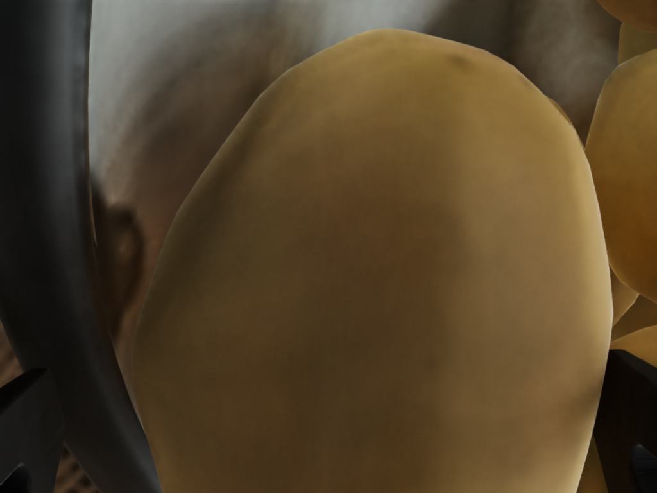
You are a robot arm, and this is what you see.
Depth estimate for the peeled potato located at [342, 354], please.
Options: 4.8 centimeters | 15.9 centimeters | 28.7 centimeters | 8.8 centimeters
8.8 centimeters
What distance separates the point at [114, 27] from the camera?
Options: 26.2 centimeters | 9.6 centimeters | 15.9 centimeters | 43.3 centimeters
9.6 centimeters
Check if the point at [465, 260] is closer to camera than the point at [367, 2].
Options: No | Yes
Yes
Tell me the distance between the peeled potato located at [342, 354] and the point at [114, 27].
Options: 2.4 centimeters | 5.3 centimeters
5.3 centimeters
